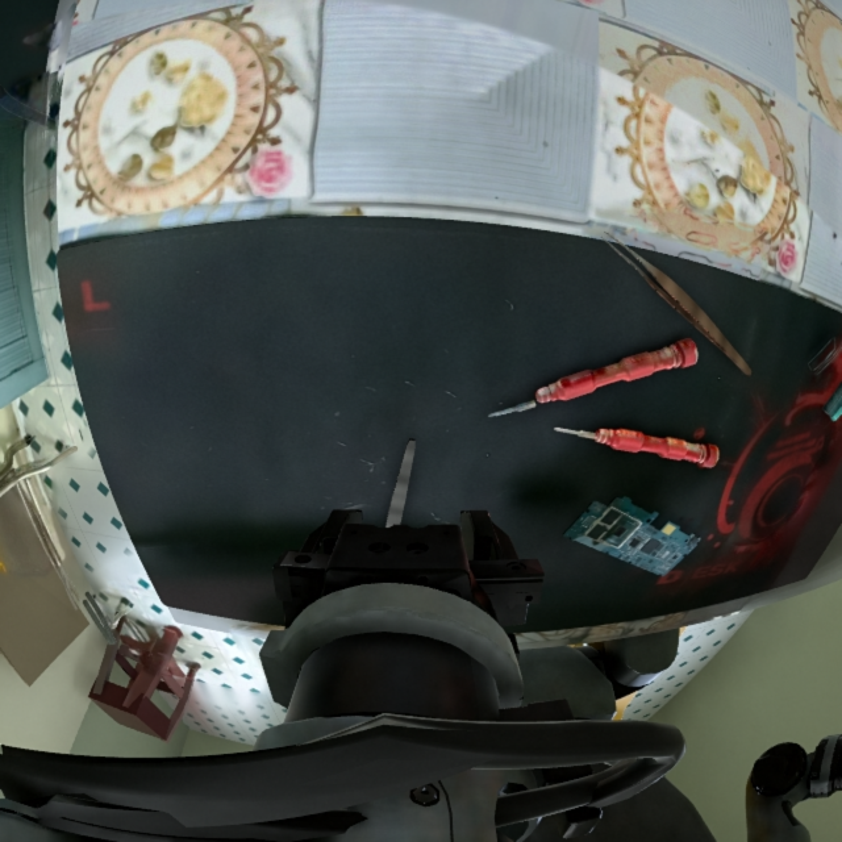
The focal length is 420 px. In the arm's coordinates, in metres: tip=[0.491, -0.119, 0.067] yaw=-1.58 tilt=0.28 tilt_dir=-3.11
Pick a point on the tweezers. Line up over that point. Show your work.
Tweezers: at (404, 482)
Going straight down, the gripper lands at: (409, 474)
Error right in the image ≈ -0.003 m
Error up in the image ≈ -0.005 m
Image right, in the arm's axes = (cos(yaw), sin(yaw)) = (cos(-1.58), sin(-1.58)) = (-0.009, -1.000)
Image up, in the arm's axes = (-sin(yaw), cos(yaw)) = (1.000, -0.009)
Move = error right * image right + error up * image up = -0.003 * (-0.009, -1.000) + (-0.005) * (1.000, -0.009) = (-0.005, 0.003) m
Target = tip + move = (0.491, -0.119) + (-0.005, 0.003) = (0.486, -0.116) m
Length of the move = sqrt((-0.005)^2 + 0.003^2) = 0.006 m
Already lined up (within 0.02 m)? 0.006 < 0.02, so yes
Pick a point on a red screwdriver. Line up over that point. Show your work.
Red screwdriver: at (709, 454)
Going straight down, the gripper lands at: (409, 474)
Error right in the image ≈ 0.190 m
Error up in the image ≈ 0.013 m
Image right, in the arm's axes = (cos(yaw), sin(yaw)) = (cos(-1.58), sin(-1.58)) = (-0.009, -1.000)
Image up, in the arm's axes = (-sin(yaw), cos(yaw)) = (1.000, -0.009)
Move = error right * image right + error up * image up = 0.190 * (-0.009, -1.000) + 0.013 * (1.000, -0.009) = (0.011, -0.190) m
Target = tip + move = (0.491, -0.119) + (0.011, -0.190) = (0.502, -0.309) m
Length of the move = sqrt(0.011^2 + (-0.190)^2) = 0.190 m
Already lined up (within 0.02 m)? 0.190 >= 0.02, so no
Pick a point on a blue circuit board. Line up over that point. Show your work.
Blue circuit board: at (620, 516)
Going straight down, the gripper lands at: (409, 474)
Error right in the image ≈ 0.139 m
Error up in the image ≈ -0.039 m
Image right, in the arm's axes = (cos(yaw), sin(yaw)) = (cos(-1.58), sin(-1.58)) = (-0.009, -1.000)
Image up, in the arm's axes = (-sin(yaw), cos(yaw)) = (1.000, -0.009)
Move = error right * image right + error up * image up = 0.139 * (-0.009, -1.000) + (-0.039) * (1.000, -0.009) = (-0.040, -0.139) m
Target = tip + move = (0.491, -0.119) + (-0.040, -0.139) = (0.451, -0.258) m
Length of the move = sqrt((-0.040)^2 + (-0.139)^2) = 0.145 m
Already lined up (within 0.02 m)? 0.145 >= 0.02, so no
